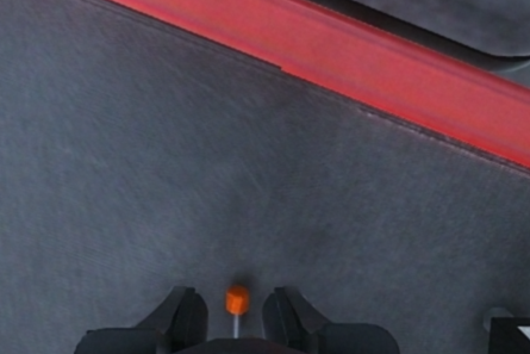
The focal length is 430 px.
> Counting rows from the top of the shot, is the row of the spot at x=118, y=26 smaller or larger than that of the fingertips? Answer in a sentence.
The row number is smaller for the spot at x=118, y=26.
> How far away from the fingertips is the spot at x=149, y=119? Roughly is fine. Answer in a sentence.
The straight-line distance between the gripper tips and the spot at x=149, y=119 is 4 inches.
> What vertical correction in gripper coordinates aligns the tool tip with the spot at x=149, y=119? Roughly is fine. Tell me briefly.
Shift 3 inches up.
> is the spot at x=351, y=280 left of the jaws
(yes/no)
No
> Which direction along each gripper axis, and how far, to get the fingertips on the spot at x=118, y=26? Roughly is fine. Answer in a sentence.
In the end effector's own frame, reaching the spot at x=118, y=26 takes a move of 2 inches to the left, 5 inches up and 0 inches forward.
